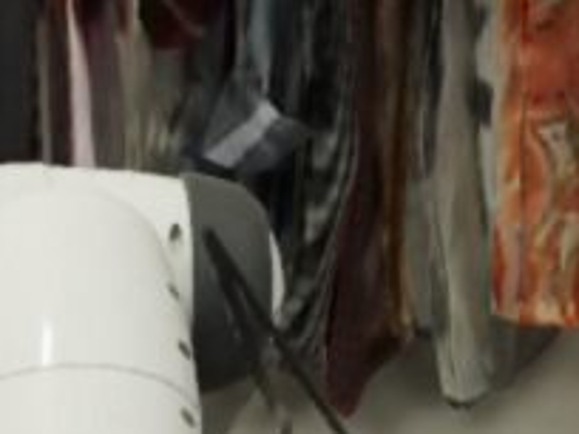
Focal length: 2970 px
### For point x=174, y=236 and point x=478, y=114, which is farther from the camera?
Point x=478, y=114.

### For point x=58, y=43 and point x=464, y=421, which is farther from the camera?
Point x=464, y=421.

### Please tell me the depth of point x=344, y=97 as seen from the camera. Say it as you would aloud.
One hundred seventy-one centimetres.

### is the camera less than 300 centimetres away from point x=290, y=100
Yep.

